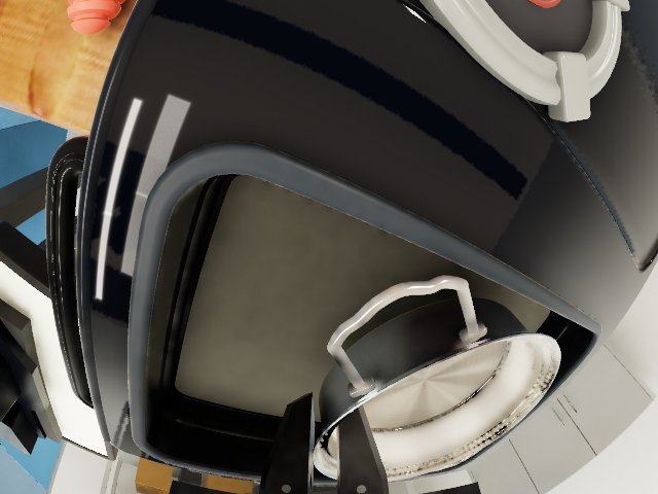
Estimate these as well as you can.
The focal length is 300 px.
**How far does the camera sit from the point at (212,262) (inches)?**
The depth is 4.0 in.

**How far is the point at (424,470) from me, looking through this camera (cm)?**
Looks like 11.4 cm.

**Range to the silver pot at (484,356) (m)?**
Somewhere near 0.115 m.

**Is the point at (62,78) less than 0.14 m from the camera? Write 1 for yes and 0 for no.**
1

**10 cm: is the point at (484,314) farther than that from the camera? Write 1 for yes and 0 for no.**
0

